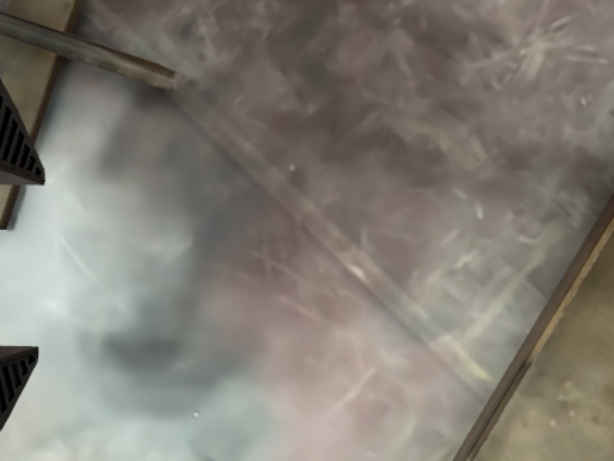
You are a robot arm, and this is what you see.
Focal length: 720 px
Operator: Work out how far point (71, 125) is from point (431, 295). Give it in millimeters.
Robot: 146
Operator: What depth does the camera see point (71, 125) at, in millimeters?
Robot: 261
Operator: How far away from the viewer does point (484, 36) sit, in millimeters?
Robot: 261
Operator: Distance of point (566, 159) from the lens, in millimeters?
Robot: 260
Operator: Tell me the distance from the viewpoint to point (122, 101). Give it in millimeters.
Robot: 261
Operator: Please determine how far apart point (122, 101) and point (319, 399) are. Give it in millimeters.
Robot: 130
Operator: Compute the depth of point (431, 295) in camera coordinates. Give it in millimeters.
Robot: 259
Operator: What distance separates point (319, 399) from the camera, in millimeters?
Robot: 258
